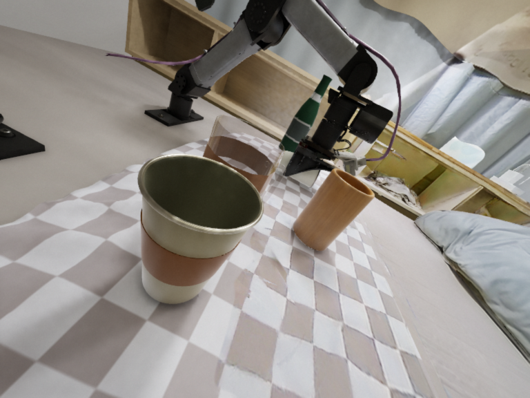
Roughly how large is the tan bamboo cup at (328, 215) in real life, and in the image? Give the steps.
Real size ~ 13.7 cm
Edge pixels: (306, 245), (357, 178)
Apparent size = sqrt((357 - 306)**2 + (245 - 178)**2) = 84 px
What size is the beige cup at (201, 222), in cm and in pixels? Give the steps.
Real size ~ 10.6 cm
Edge pixels: (198, 155), (204, 285)
Apparent size = sqrt((204 - 198)**2 + (285 - 155)**2) = 130 px
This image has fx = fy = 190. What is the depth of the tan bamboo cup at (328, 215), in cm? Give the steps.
Distance = focal length * real size / apparent size = 190 * 13.7 / 84 = 31.0 cm
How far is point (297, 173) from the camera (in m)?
0.479
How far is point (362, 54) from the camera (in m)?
0.372
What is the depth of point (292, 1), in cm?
38.8
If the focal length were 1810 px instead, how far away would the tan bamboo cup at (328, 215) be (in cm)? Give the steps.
Distance = focal length * real size / apparent size = 1810 * 13.7 / 84 = 295.2 cm
